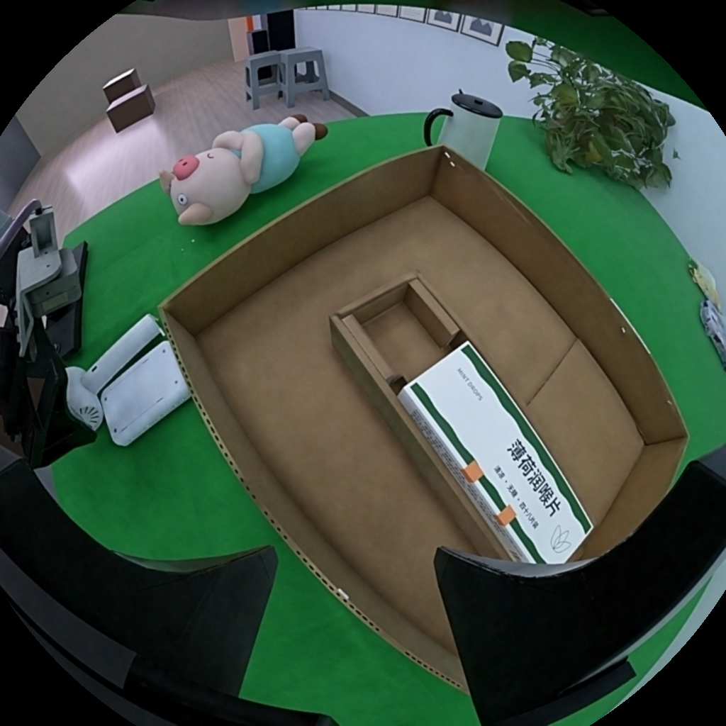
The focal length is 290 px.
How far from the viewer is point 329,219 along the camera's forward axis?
260 millimetres

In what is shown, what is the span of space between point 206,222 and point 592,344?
469 millimetres

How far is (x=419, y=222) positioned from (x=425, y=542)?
0.332 meters

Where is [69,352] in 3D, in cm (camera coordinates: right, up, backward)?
(-35.8, 1.3, -23.3)

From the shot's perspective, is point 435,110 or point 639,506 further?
point 435,110

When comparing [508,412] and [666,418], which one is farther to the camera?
[666,418]

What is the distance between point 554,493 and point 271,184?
16.88 inches

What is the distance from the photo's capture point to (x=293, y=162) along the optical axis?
1.010 feet

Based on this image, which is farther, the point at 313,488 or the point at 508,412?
the point at 313,488

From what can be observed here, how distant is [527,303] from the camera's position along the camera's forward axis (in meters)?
0.289

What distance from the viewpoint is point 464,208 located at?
12.18 inches

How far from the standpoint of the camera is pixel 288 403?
24.0 centimetres

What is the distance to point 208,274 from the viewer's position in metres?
0.202

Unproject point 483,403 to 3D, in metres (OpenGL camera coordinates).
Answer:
(0.076, -0.025, -0.176)

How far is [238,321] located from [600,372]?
1.298 feet

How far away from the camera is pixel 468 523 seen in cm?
17.8

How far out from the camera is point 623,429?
0.241 m
